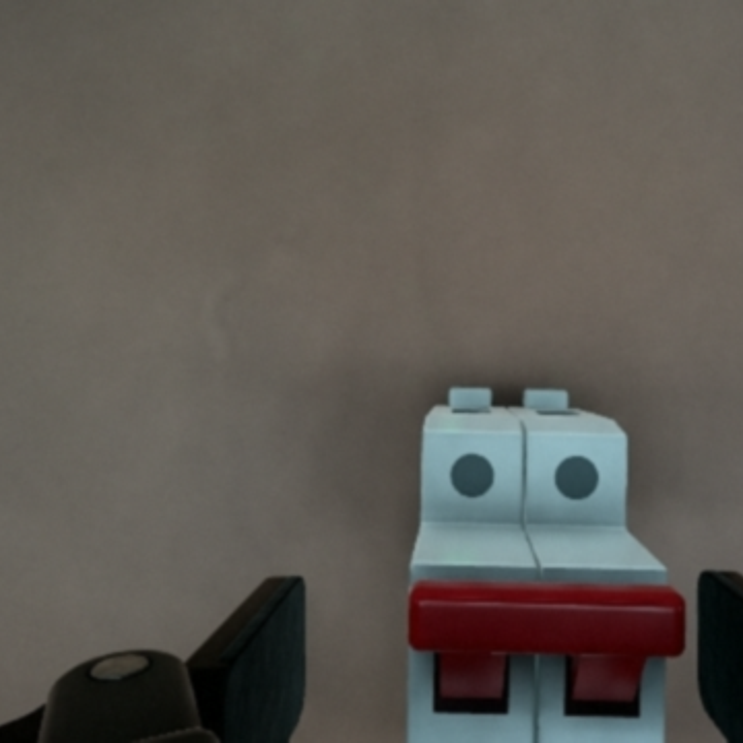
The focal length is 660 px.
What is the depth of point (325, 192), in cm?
16.5
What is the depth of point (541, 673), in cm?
9.1
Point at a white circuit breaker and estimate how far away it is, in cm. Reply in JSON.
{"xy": [597, 609], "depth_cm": 8.1}
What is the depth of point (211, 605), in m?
0.164
